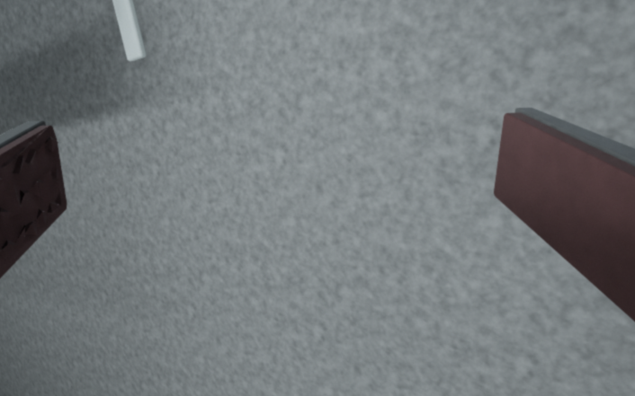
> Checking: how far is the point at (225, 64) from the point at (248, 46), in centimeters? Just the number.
10
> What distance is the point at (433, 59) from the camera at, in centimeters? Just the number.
96
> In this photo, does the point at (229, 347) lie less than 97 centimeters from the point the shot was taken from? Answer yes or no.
No
